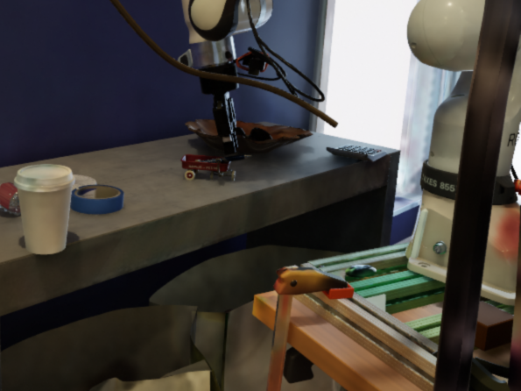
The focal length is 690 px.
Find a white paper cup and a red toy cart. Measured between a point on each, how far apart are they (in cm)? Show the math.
White paper cup: at (52, 226), depth ≈ 100.7 cm
Red toy cart: at (192, 170), depth ≈ 142.5 cm
Offset across the image ≈ 21.9 cm
Depth offset = 142.5 - 100.7 = 41.8 cm
Total distance = √(offset across the image² + depth offset²) = √(21.9² + 41.8²) = 47.2 cm
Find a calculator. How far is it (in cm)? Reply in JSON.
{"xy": [341, 151], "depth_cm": 162.3}
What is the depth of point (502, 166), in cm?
94.1
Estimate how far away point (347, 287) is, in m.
0.89
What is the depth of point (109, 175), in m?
1.44
